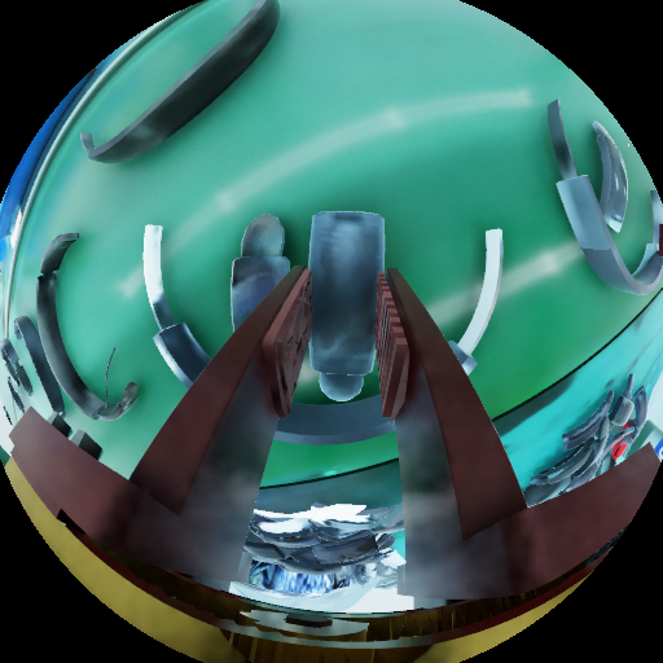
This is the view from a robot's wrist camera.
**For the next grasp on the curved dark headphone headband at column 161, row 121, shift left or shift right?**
left

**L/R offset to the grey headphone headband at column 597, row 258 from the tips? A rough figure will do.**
16 centimetres right

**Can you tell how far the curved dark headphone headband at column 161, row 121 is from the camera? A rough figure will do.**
roughly 7 centimetres

